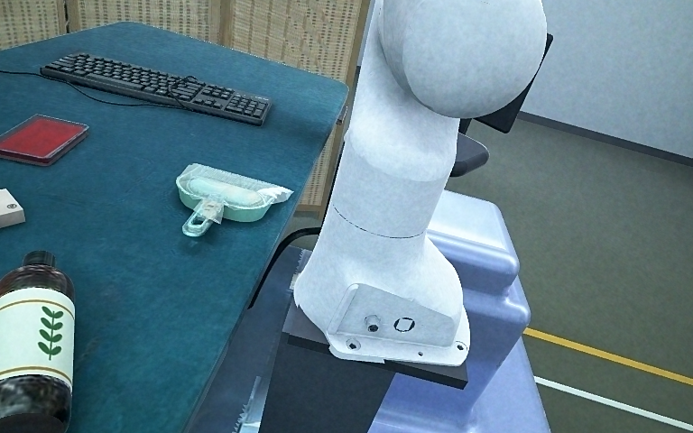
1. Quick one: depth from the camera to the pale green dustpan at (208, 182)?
about 64.6 centimetres
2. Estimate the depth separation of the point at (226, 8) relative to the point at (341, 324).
about 93.9 centimetres
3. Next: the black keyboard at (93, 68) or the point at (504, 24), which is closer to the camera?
the point at (504, 24)
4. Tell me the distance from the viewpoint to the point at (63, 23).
about 144.1 centimetres
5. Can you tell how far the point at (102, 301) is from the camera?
about 47.0 centimetres
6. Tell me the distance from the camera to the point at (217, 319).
about 48.7 centimetres
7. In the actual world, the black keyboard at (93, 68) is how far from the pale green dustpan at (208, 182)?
about 51.7 centimetres
